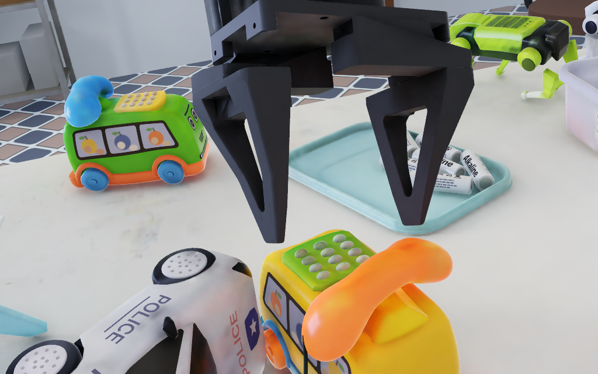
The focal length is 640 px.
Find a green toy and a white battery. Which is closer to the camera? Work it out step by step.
Green toy: at (490, 34), depth ≈ 64.2 cm
White battery: at (473, 163), depth ≈ 51.7 cm
Comparison: 51.7 < 64.2
Closer: white battery
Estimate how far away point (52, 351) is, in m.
0.27
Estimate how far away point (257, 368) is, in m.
0.34
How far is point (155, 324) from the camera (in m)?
0.28
